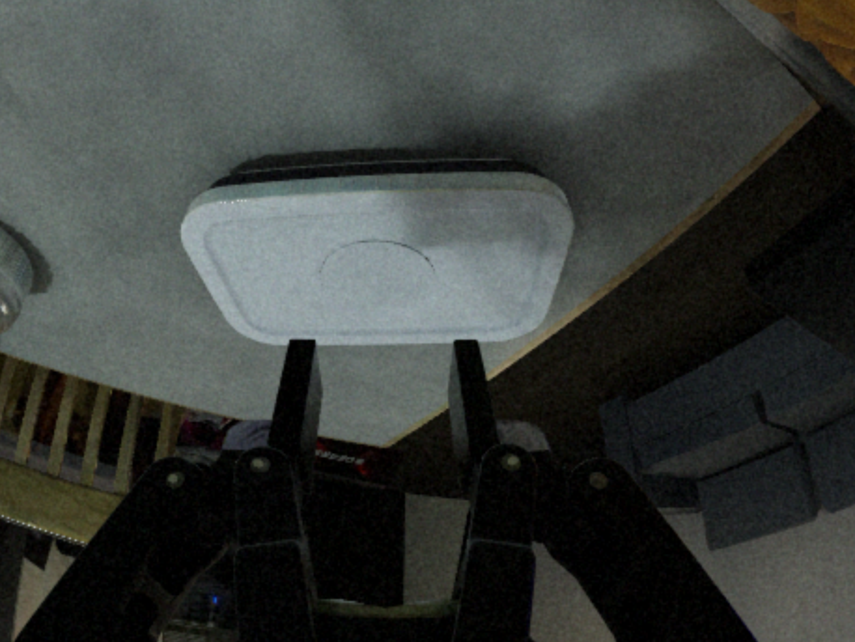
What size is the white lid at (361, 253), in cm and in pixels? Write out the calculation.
Real size ≈ 15.9 cm
Edges: (190, 258), (569, 247)
Size in the image = √((569 − 190)² + (258 − 247)²) = 379 px
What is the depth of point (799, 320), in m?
0.33
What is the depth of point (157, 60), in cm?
15.2
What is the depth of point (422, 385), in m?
0.37
